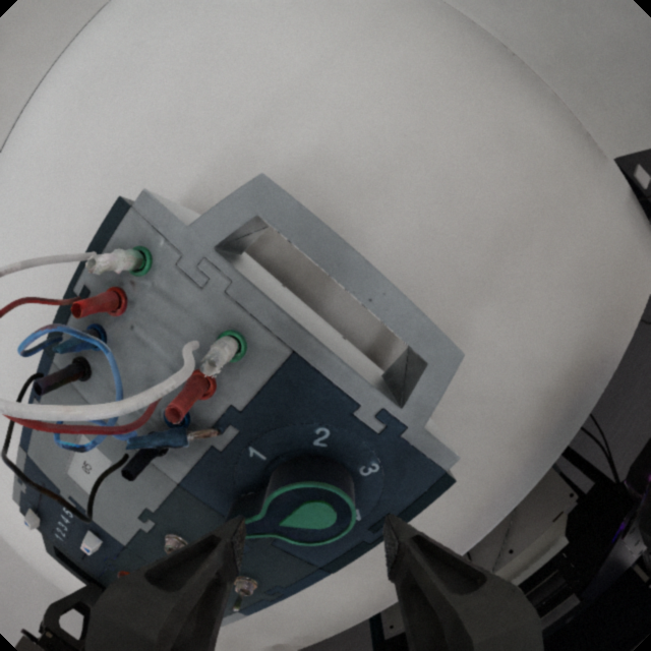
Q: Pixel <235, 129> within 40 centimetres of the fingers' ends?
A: yes
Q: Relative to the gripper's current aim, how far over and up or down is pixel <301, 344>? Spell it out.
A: one centimetre left, seven centimetres up
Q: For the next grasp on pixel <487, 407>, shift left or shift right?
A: right
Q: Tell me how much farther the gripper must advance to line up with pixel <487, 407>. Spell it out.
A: twelve centimetres
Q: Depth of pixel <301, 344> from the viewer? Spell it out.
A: thirteen centimetres
